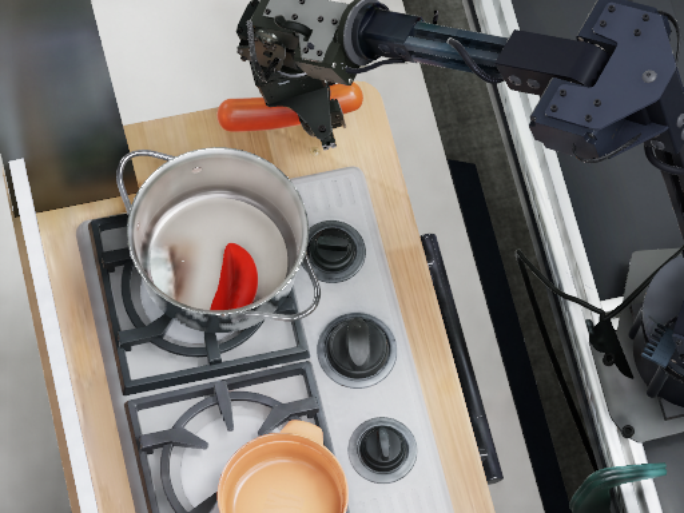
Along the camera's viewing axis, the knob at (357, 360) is 5.6 feet out.
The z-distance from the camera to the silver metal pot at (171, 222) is 5.7 feet.
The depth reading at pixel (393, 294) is 5.7 feet.
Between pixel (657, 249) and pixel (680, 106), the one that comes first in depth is pixel (680, 106).
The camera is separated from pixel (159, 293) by 5.4 feet.
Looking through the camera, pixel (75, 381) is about 5.6 feet away.
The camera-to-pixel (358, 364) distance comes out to 5.6 feet.
